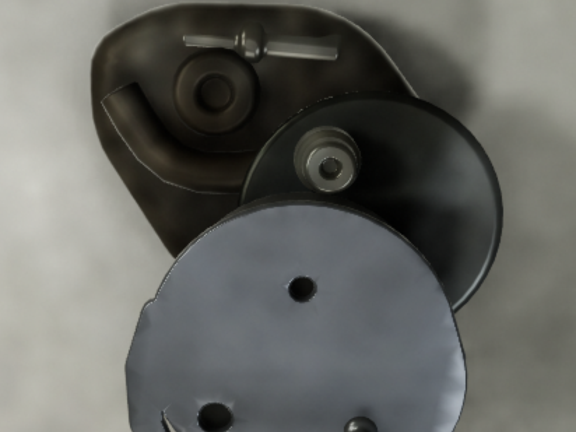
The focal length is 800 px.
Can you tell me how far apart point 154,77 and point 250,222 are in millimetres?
38

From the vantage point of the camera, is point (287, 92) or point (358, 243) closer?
point (358, 243)

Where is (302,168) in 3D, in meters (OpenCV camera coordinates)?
(0.002, -0.008, 0.133)

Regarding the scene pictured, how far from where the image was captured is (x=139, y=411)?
0.131 metres

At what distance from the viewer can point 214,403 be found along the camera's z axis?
13.4 cm

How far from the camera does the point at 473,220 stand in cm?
14.5

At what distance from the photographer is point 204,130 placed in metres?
0.145

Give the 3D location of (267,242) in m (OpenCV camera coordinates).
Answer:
(-0.003, 0.004, 0.125)

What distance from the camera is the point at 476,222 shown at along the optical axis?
14.5 centimetres

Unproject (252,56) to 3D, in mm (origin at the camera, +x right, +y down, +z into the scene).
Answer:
(-7, -29, 143)

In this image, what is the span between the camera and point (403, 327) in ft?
0.423

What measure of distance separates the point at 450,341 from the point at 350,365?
16 millimetres

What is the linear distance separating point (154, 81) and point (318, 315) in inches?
2.07

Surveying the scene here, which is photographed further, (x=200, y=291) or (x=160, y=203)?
(x=160, y=203)

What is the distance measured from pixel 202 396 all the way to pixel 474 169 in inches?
2.39

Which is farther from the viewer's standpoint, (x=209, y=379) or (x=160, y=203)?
(x=160, y=203)

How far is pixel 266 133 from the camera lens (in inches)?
5.82

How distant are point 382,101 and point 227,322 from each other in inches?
1.82

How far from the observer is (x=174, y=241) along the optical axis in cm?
15.3

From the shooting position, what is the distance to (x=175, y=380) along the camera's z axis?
0.130m
